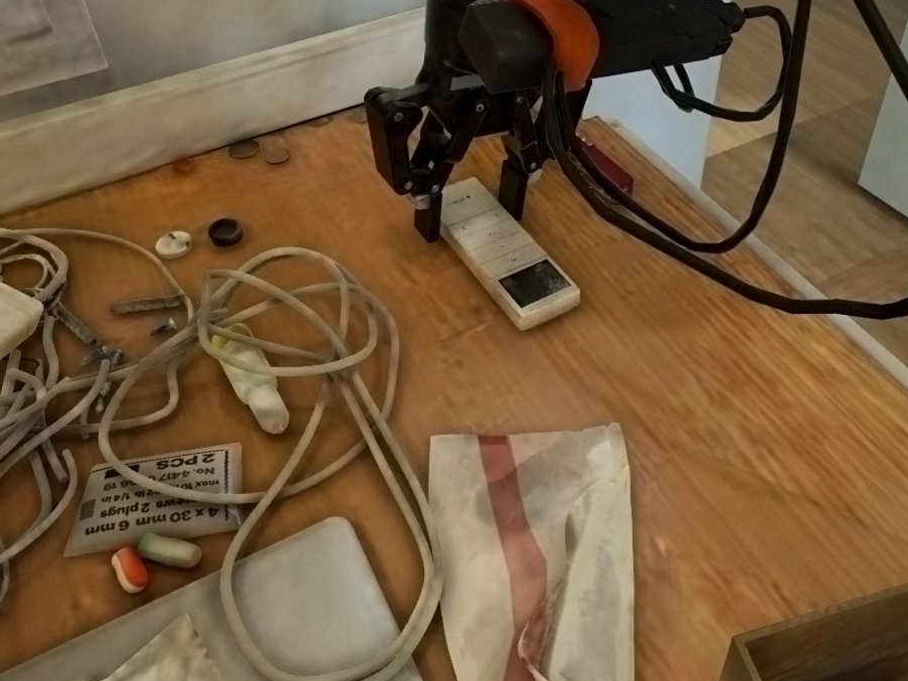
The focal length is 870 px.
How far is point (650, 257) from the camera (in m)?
0.552
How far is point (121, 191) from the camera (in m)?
0.617
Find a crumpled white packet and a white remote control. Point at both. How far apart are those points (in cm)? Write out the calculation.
Crumpled white packet: at (534, 530), depth ≈ 39.6 cm
White remote control: at (498, 264), depth ≈ 52.8 cm
Difference in the image plane ≈ 11.8 cm
Depth difference = 52.8 - 39.6 = 13.2 cm
Straight-line distance = √(difference in the image plane² + depth difference²) = √(11.8² + 13.2²) = 17.7 cm
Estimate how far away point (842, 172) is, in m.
1.796
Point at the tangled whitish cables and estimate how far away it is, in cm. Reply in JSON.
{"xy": [408, 638], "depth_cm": 35.8}
